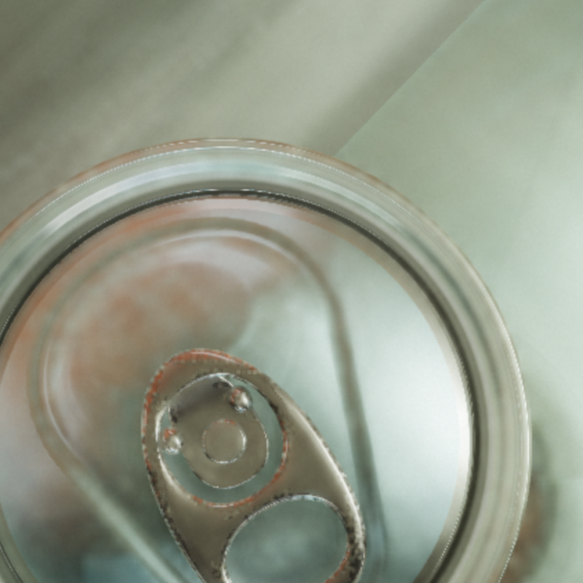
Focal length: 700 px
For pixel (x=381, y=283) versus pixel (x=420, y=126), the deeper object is pixel (x=420, y=126).
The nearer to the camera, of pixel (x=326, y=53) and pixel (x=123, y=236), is pixel (x=123, y=236).
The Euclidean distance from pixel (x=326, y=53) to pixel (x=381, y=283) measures 116 millimeters.
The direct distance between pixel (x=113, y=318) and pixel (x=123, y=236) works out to 8 millimeters.
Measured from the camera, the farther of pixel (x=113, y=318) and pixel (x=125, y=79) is pixel (x=125, y=79).
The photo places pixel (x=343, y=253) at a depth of 65 millimeters.
